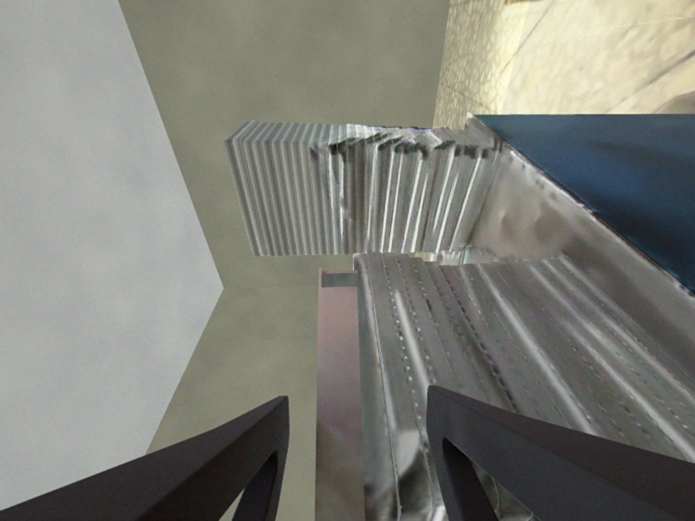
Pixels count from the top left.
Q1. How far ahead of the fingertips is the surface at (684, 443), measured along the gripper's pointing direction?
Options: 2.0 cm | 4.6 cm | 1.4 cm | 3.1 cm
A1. 4.6 cm

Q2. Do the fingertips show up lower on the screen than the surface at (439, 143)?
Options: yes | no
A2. yes

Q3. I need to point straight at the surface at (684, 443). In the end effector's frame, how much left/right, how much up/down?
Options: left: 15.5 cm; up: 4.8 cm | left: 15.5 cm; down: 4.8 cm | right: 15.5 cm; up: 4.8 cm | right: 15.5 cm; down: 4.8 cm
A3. right: 15.5 cm; down: 4.8 cm

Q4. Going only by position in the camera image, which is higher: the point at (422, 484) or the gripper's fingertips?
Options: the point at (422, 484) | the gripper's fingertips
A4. the gripper's fingertips

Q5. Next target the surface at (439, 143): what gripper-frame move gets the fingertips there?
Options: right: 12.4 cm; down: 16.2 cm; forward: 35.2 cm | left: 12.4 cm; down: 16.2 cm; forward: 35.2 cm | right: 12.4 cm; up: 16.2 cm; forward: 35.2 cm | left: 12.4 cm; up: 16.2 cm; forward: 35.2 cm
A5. right: 12.4 cm; up: 16.2 cm; forward: 35.2 cm

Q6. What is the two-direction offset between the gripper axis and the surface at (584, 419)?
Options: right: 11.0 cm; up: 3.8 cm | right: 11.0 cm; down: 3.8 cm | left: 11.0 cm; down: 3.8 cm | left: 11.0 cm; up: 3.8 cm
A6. right: 11.0 cm; down: 3.8 cm

